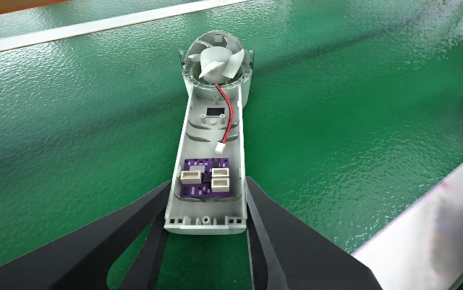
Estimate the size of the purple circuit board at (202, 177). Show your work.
True size: about 2.8 cm
Edge pixels: (181, 178), (229, 177)
Apparent size = sqrt((229 - 181)^2 + (178 - 177)^2) = 48 px
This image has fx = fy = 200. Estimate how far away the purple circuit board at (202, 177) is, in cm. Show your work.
Depth = focal length * true size / apparent size = 200 * 2.8 / 48 = 11.7 cm
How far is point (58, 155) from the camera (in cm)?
16.5
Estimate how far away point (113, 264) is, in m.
0.12
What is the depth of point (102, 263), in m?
0.06
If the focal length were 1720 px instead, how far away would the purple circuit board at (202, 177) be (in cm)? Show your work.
Depth = focal length * true size / apparent size = 1720 * 2.8 / 48 = 100.3 cm
